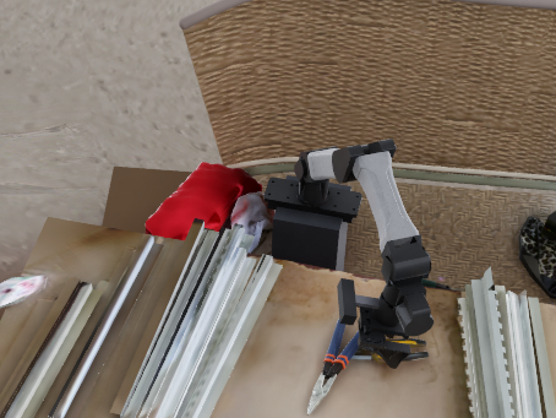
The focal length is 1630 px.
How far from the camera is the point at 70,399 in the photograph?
9.837 feet

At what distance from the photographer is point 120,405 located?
2.979m

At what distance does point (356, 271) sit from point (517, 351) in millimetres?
818

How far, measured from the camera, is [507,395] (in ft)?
9.817

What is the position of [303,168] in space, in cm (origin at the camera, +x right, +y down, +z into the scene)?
(5.1, -8.2, 331.3)

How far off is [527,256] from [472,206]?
0.756 ft

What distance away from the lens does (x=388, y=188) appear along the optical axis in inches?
116.72

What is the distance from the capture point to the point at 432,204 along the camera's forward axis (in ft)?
13.325

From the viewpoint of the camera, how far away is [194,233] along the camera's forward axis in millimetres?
3314

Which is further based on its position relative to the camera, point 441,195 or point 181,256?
point 441,195

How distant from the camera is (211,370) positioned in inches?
120.39

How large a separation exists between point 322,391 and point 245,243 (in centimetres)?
43.2

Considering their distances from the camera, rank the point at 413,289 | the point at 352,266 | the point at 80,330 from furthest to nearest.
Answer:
the point at 352,266
the point at 80,330
the point at 413,289

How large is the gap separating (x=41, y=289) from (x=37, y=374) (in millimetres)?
235

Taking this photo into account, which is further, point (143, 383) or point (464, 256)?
point (464, 256)

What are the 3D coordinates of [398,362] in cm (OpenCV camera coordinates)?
(22.7, 28.9, 307.1)

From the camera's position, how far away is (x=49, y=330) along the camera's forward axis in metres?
3.108
